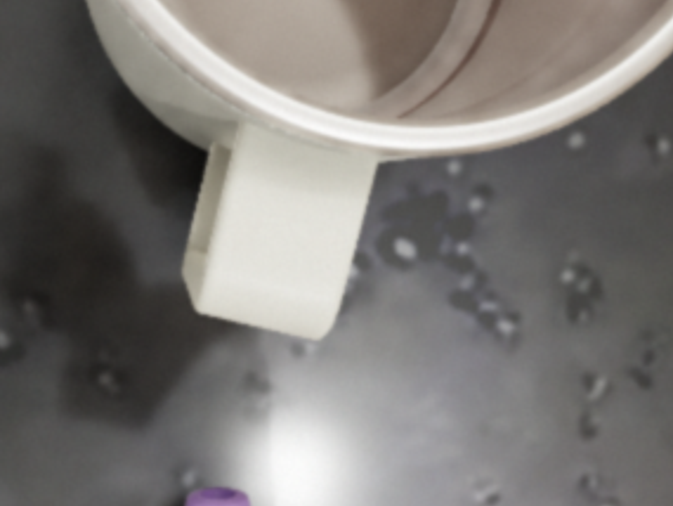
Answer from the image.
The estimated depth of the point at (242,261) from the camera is 11.8 cm.
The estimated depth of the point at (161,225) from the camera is 20.0 cm.
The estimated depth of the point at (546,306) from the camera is 21.9 cm.
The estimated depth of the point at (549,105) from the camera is 11.1 cm.
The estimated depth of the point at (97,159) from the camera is 19.6 cm.
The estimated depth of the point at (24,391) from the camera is 19.7 cm.
